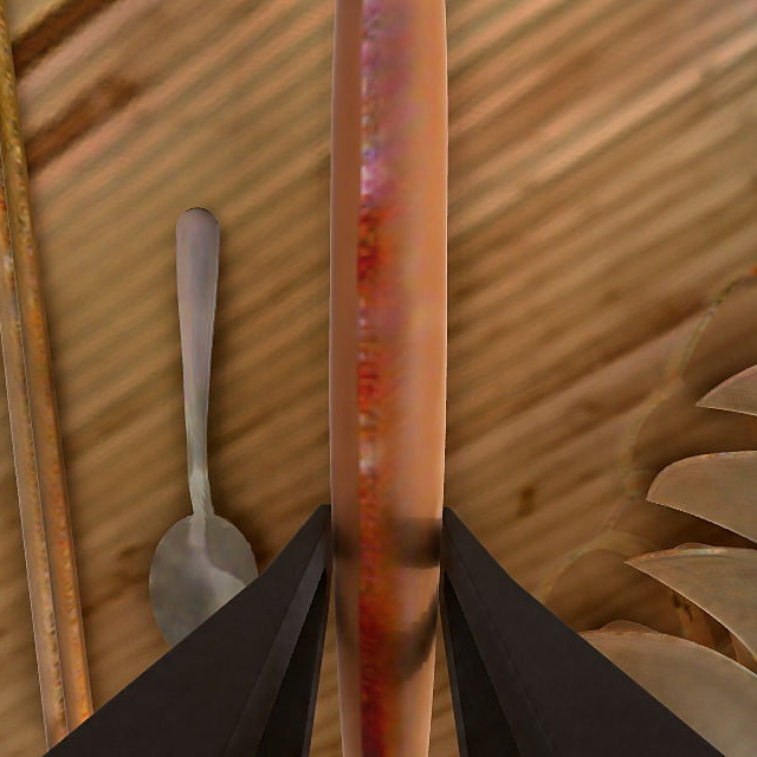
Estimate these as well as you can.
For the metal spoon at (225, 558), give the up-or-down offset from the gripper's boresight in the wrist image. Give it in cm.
down by 2.6

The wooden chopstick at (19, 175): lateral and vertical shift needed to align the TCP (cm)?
left by 10.5; up by 8.4

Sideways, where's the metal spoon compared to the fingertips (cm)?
left by 5.0

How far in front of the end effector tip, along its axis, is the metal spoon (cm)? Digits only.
0.9

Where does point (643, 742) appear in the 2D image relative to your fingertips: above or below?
below

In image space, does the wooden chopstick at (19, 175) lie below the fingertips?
no

